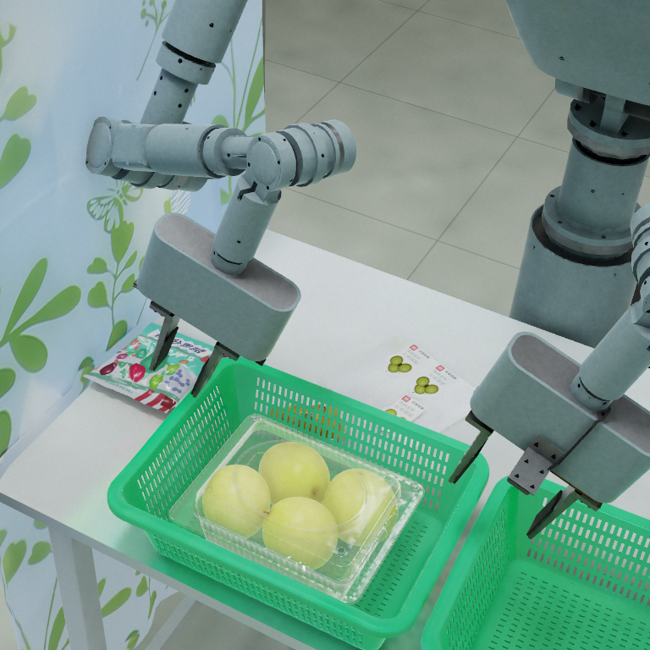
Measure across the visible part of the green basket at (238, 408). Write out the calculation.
Physical span ~ 34.7 cm
Opposite edges: (160, 425), (446, 562)
Span in pixels = sqrt((446 - 160)**2 + (562 - 425)**2) = 317 px
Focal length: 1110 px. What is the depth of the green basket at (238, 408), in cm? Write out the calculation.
Distance from the camera = focal length * physical span / span in pixels = 1110 * 34.7 / 317 = 121.5 cm
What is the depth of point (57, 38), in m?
1.158
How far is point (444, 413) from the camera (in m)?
1.406
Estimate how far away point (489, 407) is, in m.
0.976
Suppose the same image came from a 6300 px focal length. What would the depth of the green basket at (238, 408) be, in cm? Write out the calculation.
Distance from the camera = focal length * physical span / span in pixels = 6300 * 34.7 / 317 = 689.6 cm
